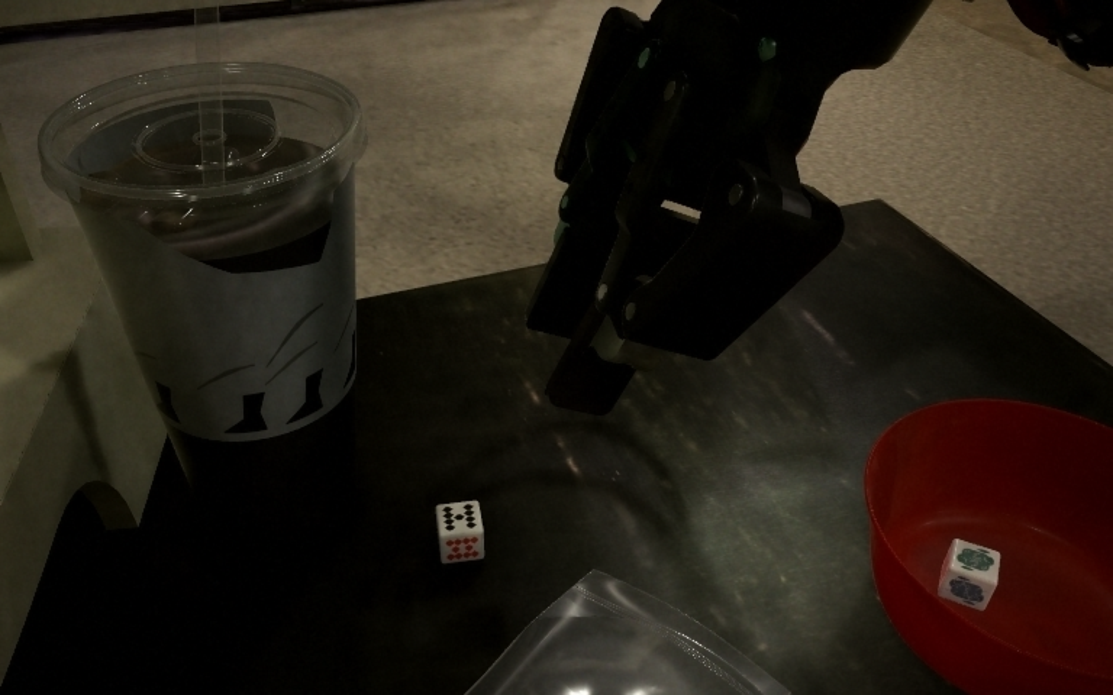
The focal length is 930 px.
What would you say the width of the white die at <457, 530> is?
16 millimeters
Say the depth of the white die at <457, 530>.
333 millimeters
